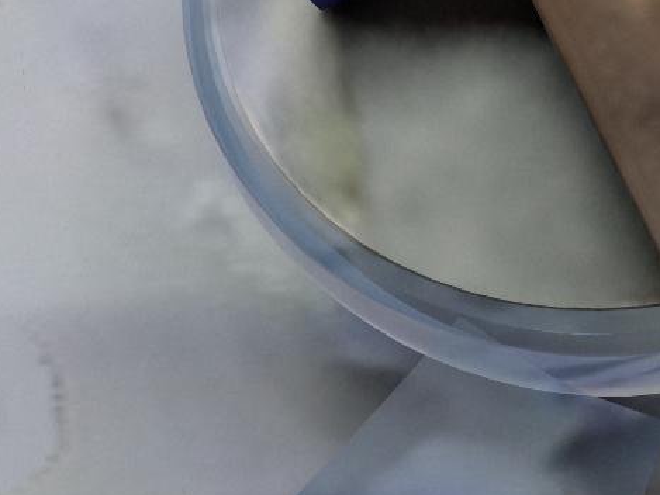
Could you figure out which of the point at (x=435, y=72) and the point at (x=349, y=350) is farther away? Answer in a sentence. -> For the point at (x=435, y=72) versus the point at (x=349, y=350), the deeper object is the point at (x=349, y=350).
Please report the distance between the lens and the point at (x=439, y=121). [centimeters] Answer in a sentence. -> In this image, the depth of the point at (x=439, y=121) is roughly 17.8 centimeters.
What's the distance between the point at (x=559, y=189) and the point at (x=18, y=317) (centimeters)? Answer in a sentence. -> As the crow flies, the point at (x=559, y=189) to the point at (x=18, y=317) is 13.2 centimeters.
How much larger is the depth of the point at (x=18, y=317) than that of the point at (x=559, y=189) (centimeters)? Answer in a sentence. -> Taking the point at (x=559, y=189) as the reference, the point at (x=18, y=317) is farther away by 7.1 centimeters.
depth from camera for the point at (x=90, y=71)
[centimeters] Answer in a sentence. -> The point at (x=90, y=71) lies at roughly 24.5 centimeters from the camera.
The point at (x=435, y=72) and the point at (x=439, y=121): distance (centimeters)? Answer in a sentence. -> The point at (x=435, y=72) and the point at (x=439, y=121) sit about 0.8 centimeters from each other.
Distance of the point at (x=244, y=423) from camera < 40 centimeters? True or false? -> True
